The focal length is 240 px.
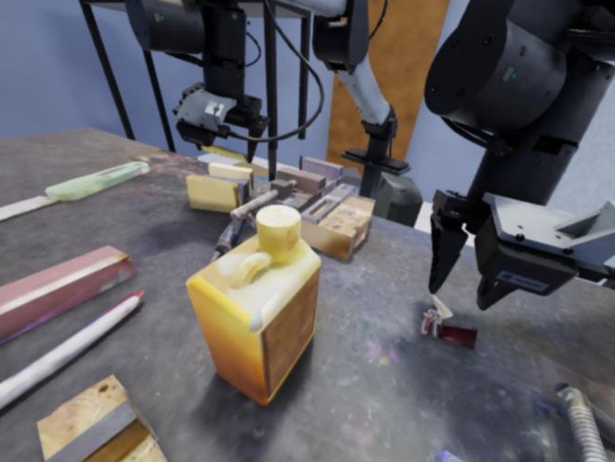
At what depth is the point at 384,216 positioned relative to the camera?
1.024 metres

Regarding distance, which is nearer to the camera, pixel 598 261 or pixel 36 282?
pixel 598 261

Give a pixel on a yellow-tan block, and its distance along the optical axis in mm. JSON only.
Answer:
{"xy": [222, 181], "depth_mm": 432}

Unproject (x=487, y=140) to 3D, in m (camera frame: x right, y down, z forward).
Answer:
(0.137, -0.068, 0.175)

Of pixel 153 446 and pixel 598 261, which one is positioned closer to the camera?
pixel 598 261

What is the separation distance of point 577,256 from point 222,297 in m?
0.203

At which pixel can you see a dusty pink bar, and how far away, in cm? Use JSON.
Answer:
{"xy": [3, 307], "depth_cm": 23.3}

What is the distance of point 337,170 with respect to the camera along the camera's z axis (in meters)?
0.437

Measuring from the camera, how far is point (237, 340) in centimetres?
14.9

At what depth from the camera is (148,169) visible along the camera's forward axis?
0.574m

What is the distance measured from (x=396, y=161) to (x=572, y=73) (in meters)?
0.592

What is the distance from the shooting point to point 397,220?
94.9cm

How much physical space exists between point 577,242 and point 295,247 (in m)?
0.162

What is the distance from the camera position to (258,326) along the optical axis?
138mm

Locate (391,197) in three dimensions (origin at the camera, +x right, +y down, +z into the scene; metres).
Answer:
(0.340, -0.135, 0.944)

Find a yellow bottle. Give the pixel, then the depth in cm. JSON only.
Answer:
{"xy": [251, 304], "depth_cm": 14.3}

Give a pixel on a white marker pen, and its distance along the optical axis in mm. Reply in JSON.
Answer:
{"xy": [50, 362], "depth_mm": 210}

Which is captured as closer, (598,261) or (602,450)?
(598,261)

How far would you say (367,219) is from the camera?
0.373m

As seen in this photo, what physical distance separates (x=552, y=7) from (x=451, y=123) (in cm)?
7.2

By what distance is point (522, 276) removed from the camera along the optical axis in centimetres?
13.4
